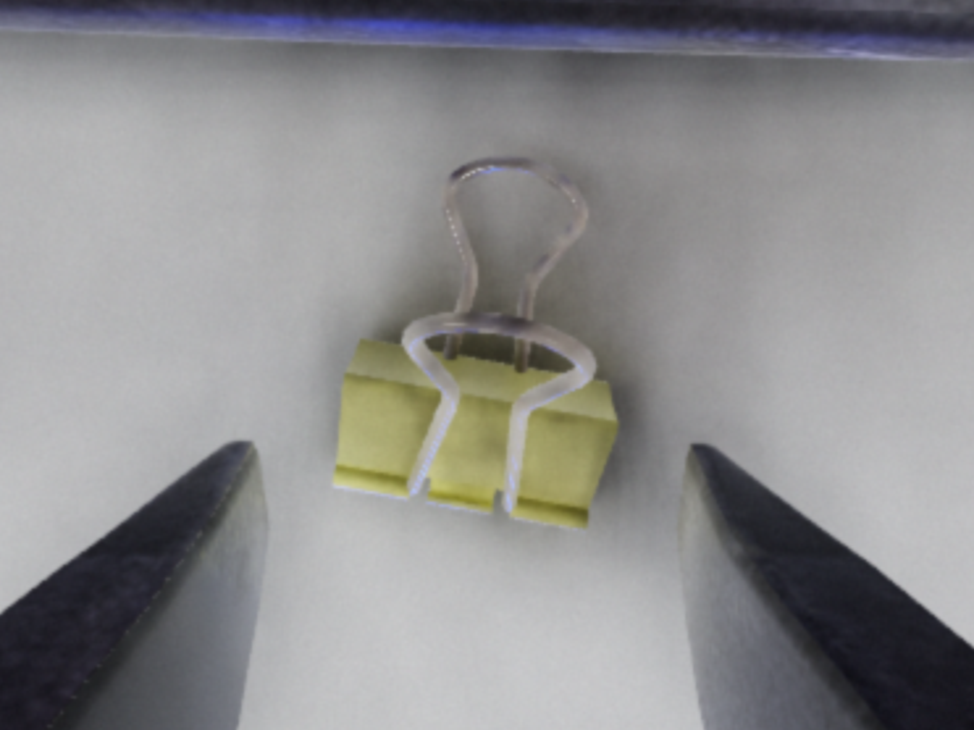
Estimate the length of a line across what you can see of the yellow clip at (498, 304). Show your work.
Real span ≈ 3.6 cm
Edges: (462, 509), (524, 157)
Span in the image = sqrt((524 - 462)^2 + (509 - 157)^2) = 357 px
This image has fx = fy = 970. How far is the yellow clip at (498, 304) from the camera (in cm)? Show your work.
Distance from the camera = focal length * real span / span in the image = 970 * 3.6 / 357 = 9.8 cm
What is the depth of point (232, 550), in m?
0.076
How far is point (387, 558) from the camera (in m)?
0.104
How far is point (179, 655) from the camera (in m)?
0.065
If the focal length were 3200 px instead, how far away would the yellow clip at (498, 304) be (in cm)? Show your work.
Distance from the camera = focal length * real span / span in the image = 3200 * 3.6 / 357 = 32.3 cm
